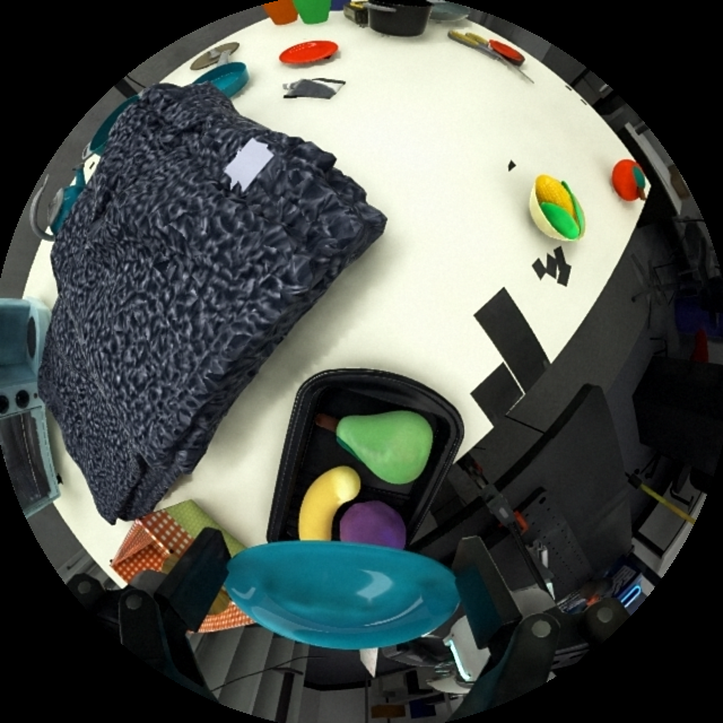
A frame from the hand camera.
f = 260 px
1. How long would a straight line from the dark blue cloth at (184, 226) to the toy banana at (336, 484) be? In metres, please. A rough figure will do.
0.23 metres.
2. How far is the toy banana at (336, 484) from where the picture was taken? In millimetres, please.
197 millimetres.
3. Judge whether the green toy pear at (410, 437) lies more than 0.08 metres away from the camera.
Yes.
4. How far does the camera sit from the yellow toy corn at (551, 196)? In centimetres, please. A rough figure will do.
17 centimetres.
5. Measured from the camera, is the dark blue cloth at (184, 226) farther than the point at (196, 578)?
Yes.
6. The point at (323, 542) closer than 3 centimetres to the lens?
No.
